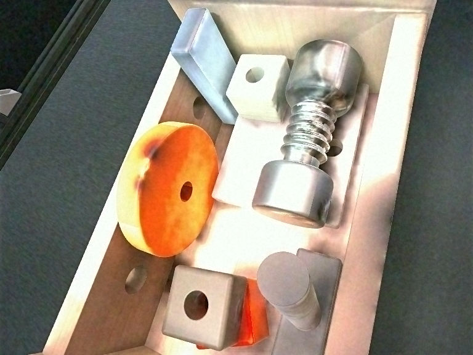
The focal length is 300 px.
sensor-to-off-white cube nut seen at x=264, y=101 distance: 0.16 m
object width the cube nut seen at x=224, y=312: 0.03 m
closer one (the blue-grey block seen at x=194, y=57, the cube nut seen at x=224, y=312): The cube nut
